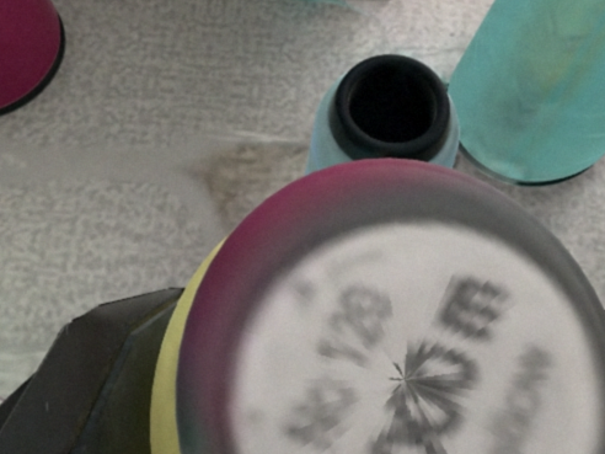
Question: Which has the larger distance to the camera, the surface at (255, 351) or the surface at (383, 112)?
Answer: the surface at (383, 112)

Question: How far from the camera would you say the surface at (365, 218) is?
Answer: about 5.5 cm

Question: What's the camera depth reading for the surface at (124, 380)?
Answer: about 7.3 cm

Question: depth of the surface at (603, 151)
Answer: about 25.6 cm

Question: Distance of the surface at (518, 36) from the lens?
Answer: about 20.8 cm

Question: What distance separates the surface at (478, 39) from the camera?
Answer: about 23.8 cm

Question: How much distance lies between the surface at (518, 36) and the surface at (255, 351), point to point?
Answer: about 18.6 cm

